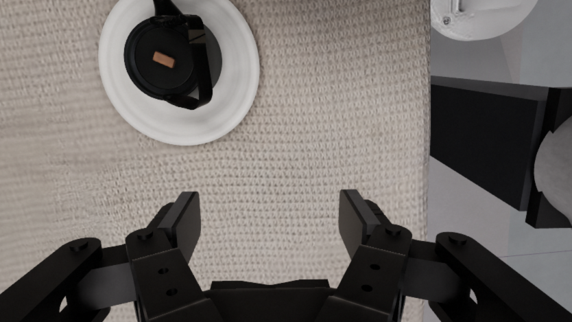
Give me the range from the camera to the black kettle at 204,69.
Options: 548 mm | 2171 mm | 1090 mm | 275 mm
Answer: 275 mm
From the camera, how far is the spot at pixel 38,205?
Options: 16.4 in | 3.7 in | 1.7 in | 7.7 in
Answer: 16.4 in
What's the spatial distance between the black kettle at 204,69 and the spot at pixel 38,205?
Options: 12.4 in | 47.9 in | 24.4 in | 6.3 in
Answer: 12.4 in
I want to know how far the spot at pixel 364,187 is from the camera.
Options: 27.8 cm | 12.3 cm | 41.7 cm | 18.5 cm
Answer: 41.7 cm
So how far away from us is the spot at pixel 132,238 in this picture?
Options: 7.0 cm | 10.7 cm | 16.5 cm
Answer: 10.7 cm
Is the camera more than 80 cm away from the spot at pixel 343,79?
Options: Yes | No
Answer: No
